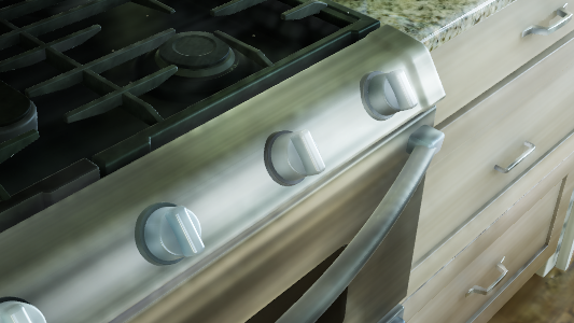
Operator: Could you estimate how far the spot at pixel 447,162 is from the camera?
Robot: ~1.22 metres.
Operator: distance from the drawer at 500,247 to the stove knob at 294,160?
Robot: ~0.92 metres.
Operator: the spot at pixel 354,318 vs the stove knob at 294,160, which is further away
Robot: The spot at pixel 354,318.
Operator: If I'm looking through this camera, how far away is the drawer at 500,247?
Robot: ~1.56 metres.
Operator: the depth at the spot at pixel 507,59?
Robot: ~1.20 metres.
Operator: Estimate the distance from the camera to the spot at pixel 332,322.
Robot: ~0.96 metres.
Operator: For the spot at pixel 498,89 and the spot at pixel 307,5, how much farther from the camera is the first?
Robot: ~0.29 metres.
Operator: Find the distance between the spot at pixel 563,69 and the camera.
Robot: ~1.39 metres.
